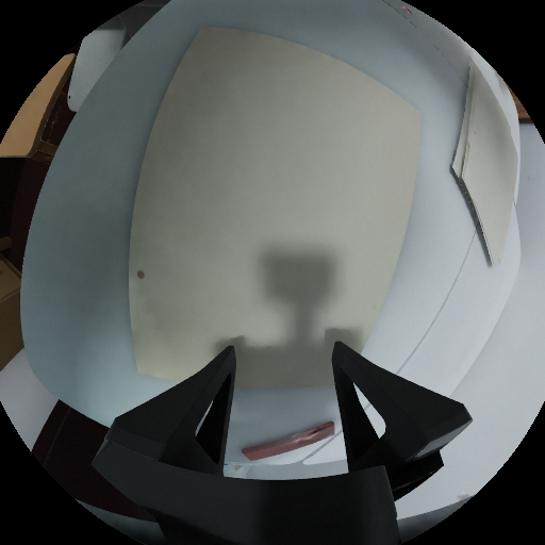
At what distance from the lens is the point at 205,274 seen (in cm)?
11.3

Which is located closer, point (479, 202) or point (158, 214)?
point (158, 214)

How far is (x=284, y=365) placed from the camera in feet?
0.474

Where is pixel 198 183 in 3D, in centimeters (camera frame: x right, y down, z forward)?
(-3.9, -4.7, 9.7)

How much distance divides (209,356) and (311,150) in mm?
145

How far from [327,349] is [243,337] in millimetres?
66

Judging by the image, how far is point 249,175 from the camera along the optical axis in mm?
101

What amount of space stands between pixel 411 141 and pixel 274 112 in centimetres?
10.8

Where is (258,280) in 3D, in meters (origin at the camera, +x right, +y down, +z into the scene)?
(-0.008, 0.005, 0.120)

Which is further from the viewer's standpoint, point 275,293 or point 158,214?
point 275,293

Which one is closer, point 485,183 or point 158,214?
point 158,214

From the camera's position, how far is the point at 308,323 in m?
0.136

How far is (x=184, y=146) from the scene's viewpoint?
0.293 ft

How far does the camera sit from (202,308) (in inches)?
4.65

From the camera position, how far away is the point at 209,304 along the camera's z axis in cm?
11.8

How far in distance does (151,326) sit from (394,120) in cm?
22.2

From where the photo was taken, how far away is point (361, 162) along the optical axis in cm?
11.1
